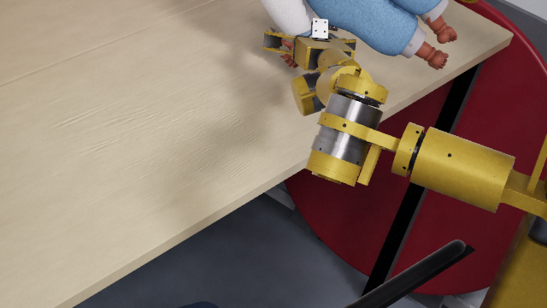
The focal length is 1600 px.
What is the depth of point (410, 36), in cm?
280.8
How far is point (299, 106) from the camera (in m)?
2.501
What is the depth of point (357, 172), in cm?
222.7
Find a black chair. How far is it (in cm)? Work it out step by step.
Location: (419, 276)
Opposite edges: (405, 270), (416, 288)
Size in pixels = √((416 - 405)² + (288 - 270)²) = 21 px
Real size ≈ 3.0 cm
Distance = focal length × real size / size in pixels = 1600 × 3.0 / 21 = 228.6 cm
